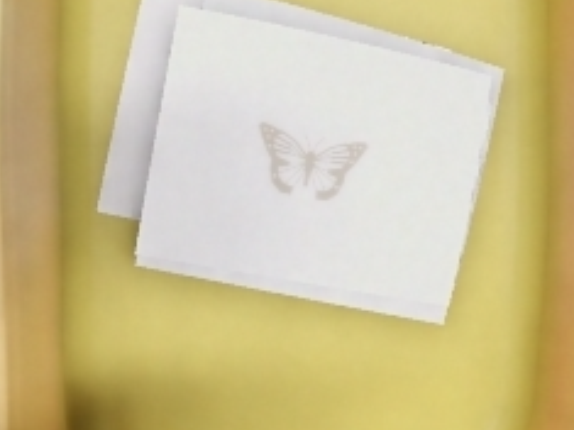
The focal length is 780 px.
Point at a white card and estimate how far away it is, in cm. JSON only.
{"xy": [367, 208], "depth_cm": 21.1}
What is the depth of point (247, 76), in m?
0.204
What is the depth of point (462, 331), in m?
0.229
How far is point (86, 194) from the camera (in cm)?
21.6
